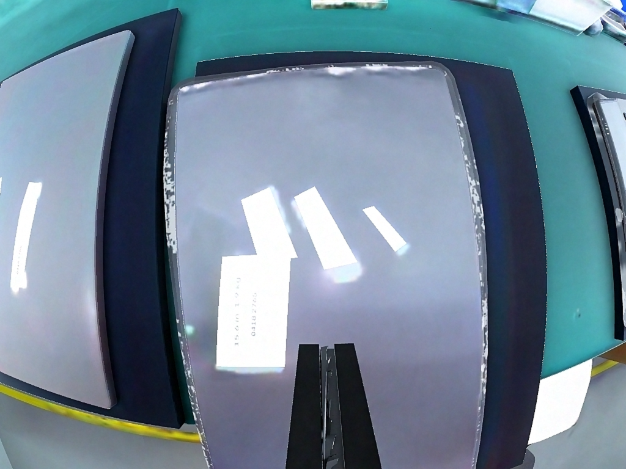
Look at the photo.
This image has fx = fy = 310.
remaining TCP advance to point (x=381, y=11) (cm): 24.2
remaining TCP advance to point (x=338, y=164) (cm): 13.8
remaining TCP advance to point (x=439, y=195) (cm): 13.0
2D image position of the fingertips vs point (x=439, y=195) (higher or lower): lower
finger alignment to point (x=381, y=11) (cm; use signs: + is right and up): [+6.7, +21.7]
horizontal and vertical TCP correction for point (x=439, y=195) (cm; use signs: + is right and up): [+8.7, +3.8]
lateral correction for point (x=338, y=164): right
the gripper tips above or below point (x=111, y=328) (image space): below
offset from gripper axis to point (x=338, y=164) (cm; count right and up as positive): [+1.4, +5.8]
